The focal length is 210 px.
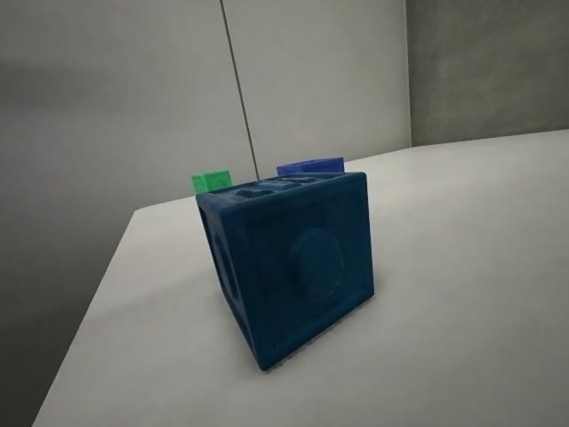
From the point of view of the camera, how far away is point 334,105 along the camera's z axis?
2.482ft

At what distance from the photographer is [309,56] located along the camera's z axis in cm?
67.7

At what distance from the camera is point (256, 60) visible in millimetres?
596

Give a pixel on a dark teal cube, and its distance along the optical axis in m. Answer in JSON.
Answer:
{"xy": [297, 262], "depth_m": 0.065}

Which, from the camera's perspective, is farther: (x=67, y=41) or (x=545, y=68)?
(x=545, y=68)

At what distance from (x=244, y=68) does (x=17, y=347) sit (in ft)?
2.594

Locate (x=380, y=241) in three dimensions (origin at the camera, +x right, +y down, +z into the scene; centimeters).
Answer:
(6.5, 1.9, 13.6)

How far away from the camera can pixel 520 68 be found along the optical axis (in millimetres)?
684

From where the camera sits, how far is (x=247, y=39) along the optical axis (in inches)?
22.68

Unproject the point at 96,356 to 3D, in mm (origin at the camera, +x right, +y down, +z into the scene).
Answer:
(-74, 57, 90)

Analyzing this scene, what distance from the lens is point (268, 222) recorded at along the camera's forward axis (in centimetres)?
6.0

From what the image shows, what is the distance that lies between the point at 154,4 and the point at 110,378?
0.679 meters

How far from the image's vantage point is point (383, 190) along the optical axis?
26.6cm

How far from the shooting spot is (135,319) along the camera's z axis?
10.8cm

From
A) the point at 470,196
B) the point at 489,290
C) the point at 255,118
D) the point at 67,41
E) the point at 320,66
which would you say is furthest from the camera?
the point at 320,66

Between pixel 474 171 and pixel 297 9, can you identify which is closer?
pixel 474 171

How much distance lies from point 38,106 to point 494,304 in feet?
2.191

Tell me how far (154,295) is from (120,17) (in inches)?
23.93
